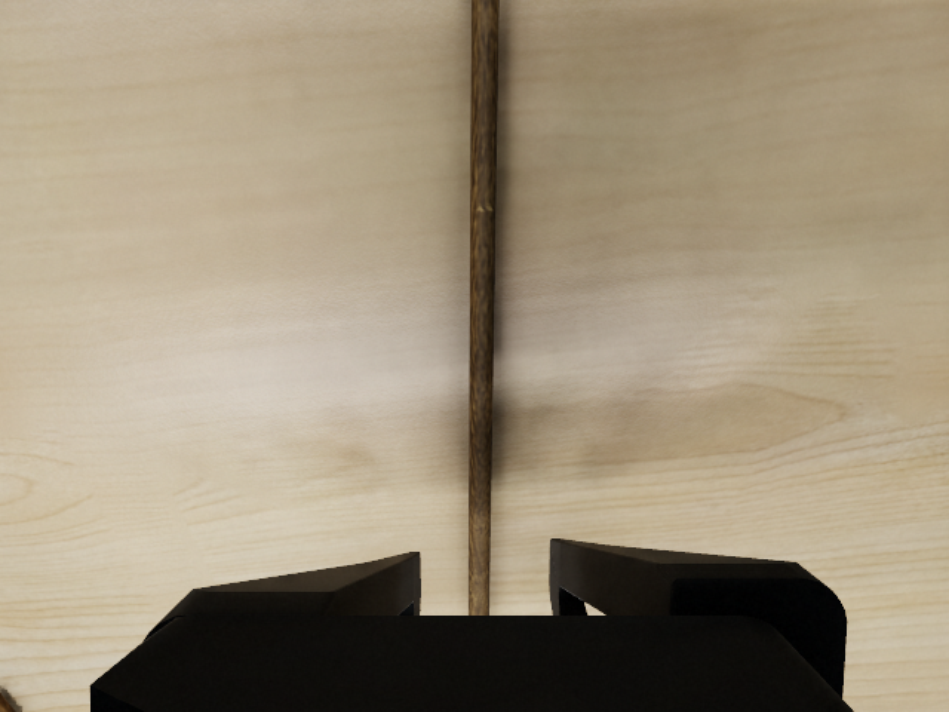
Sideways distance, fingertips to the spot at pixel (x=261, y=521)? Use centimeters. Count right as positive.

-6.6

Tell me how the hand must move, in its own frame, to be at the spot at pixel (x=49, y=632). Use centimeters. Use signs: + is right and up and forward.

[-14.6, -4.2, 4.2]

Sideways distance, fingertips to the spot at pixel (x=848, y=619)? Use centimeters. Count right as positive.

12.2

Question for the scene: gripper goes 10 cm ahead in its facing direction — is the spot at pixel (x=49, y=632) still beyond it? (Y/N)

N

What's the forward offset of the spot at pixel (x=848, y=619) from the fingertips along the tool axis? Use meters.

0.040

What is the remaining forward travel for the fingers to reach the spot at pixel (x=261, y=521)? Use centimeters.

2.4

